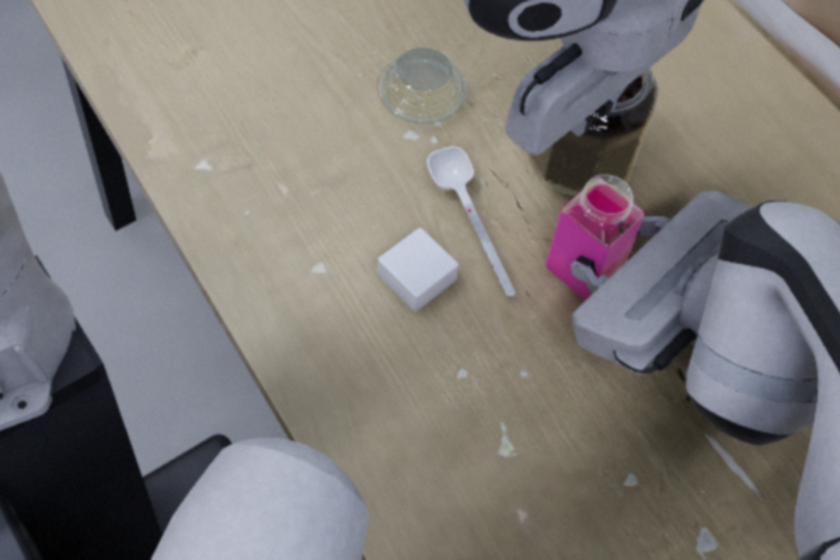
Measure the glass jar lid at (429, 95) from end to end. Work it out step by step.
Physical size: about 8.5 cm
Endpoints: (394, 60), (451, 117)
Size in pixels = sqrt((451 - 394)^2 + (117 - 60)^2) = 81 px
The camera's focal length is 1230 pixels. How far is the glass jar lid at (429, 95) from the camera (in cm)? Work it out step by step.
Distance from the camera = focal length * physical size / size in pixels = 1230 * 8.5 / 81 = 129.1 cm
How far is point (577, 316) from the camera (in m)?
1.064
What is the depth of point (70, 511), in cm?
132.2
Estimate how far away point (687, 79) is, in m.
1.337
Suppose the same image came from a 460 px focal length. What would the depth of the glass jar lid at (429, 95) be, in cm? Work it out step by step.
Distance from the camera = focal length * physical size / size in pixels = 460 * 8.5 / 81 = 48.3 cm
